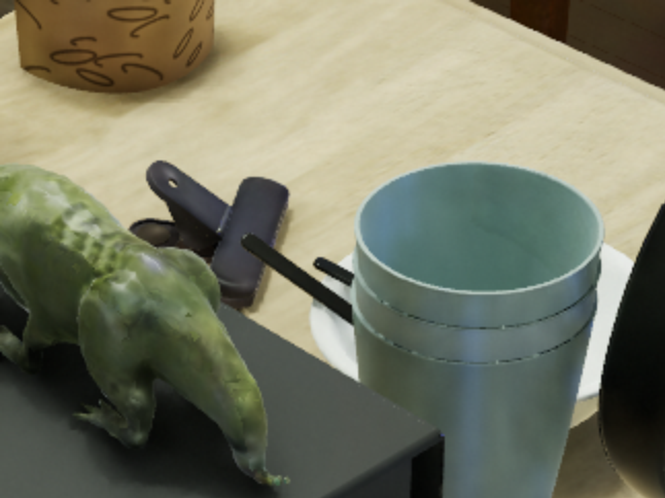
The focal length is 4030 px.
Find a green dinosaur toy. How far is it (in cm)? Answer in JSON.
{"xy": [128, 289], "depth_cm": 122.0}
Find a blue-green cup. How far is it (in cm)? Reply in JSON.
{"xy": [410, 336], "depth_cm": 142.1}
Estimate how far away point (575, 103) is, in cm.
182.1
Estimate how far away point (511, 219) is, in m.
1.483
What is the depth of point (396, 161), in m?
1.773
